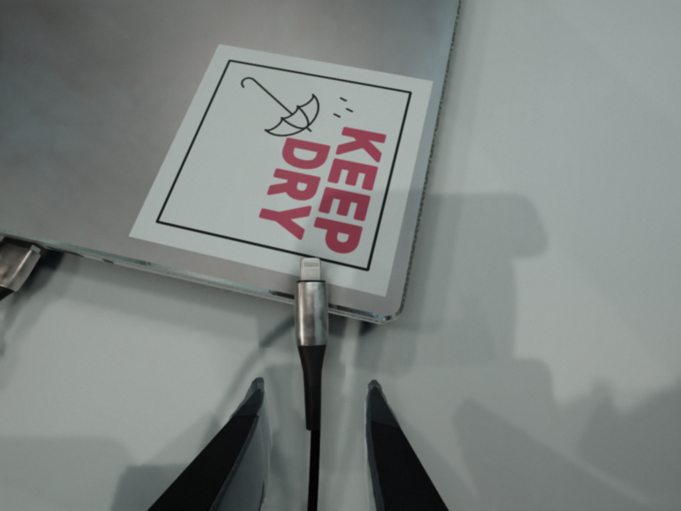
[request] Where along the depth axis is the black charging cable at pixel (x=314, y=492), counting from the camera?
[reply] 12.2 cm
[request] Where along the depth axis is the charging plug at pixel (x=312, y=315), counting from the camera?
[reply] 12.4 cm
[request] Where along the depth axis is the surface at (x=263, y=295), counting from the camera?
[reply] 14.0 cm
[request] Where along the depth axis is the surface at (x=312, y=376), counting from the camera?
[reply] 12.2 cm
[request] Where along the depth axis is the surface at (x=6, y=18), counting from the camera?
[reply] 18.1 cm
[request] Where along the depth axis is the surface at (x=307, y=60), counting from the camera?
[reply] 16.7 cm
